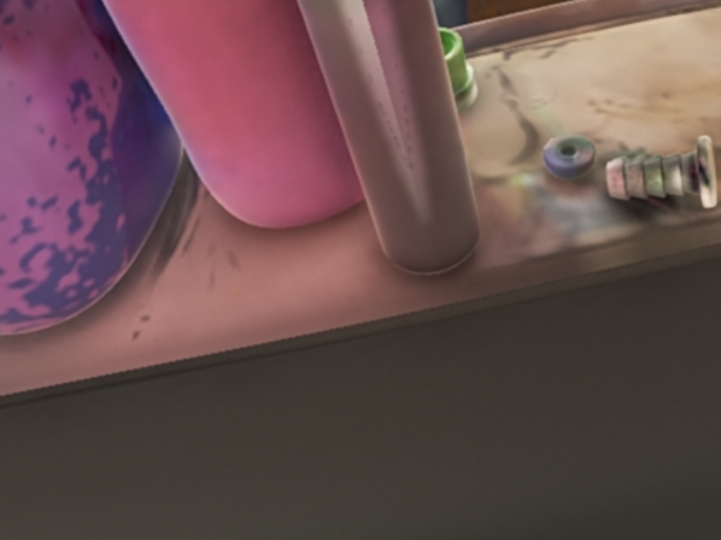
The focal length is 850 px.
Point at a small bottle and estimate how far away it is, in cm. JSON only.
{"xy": [420, 217], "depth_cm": 24.1}
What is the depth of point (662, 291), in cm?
25.3
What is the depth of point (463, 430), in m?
0.309
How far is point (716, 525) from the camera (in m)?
0.410
